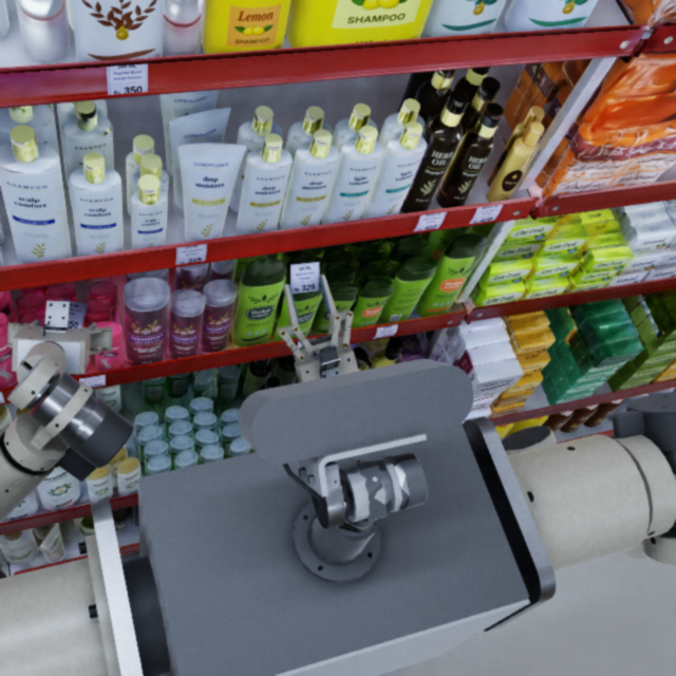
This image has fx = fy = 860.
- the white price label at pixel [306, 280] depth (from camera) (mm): 1198
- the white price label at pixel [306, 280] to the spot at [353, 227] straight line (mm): 98
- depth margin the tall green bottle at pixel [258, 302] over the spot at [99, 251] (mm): 240
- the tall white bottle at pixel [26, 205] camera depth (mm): 952
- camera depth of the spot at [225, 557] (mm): 669
